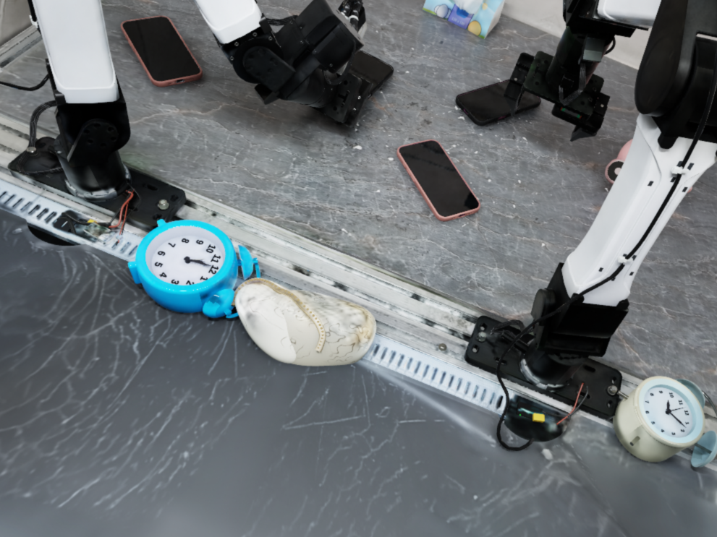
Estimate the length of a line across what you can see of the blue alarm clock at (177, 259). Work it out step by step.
Real span ≈ 11.7 cm
Opposite edges: (143, 239), (234, 293)
Span in pixels = √((234 − 143)² + (293 − 239)²) = 106 px
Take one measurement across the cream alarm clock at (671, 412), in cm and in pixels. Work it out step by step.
Real span ≈ 9.5 cm
Opposite edges: (666, 458), (675, 379)
Span in pixels = √((675 − 666)² + (458 − 379)²) = 80 px
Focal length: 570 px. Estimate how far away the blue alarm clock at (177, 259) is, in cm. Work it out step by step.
Depth = focal length × real span / span in pixels = 570 × 11.7 / 106 = 62.9 cm
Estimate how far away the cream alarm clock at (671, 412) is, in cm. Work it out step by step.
Depth = focal length × real span / span in pixels = 570 × 9.5 / 80 = 67.7 cm
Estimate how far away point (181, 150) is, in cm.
78.6
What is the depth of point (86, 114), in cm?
60.1
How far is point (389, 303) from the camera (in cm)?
73.0
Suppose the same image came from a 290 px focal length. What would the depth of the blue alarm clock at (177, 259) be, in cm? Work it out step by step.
Depth = focal length × real span / span in pixels = 290 × 11.7 / 106 = 32.0 cm
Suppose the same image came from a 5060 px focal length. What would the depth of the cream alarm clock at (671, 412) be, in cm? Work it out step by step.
Depth = focal length × real span / span in pixels = 5060 × 9.5 / 80 = 600.9 cm
